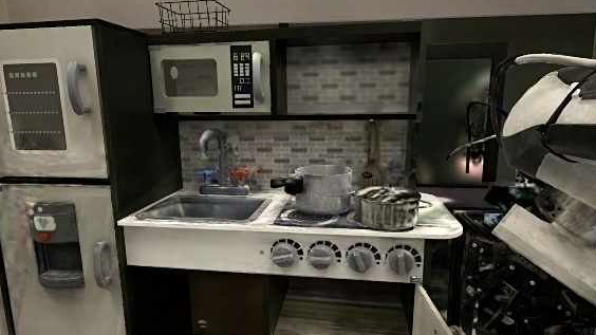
Camera-to-freezer door seen at 43,99 range in millimetres? Number only.
695
The spot at pixel 550,299 — depth in millimetres? Number only.
516
checking depth order, the oven door seen at 425,315 or the gray pot seen at 319,192 nearer the camera?
oven door
The microwave door seen at 204,69 — depth in millimetres? Number only.
800
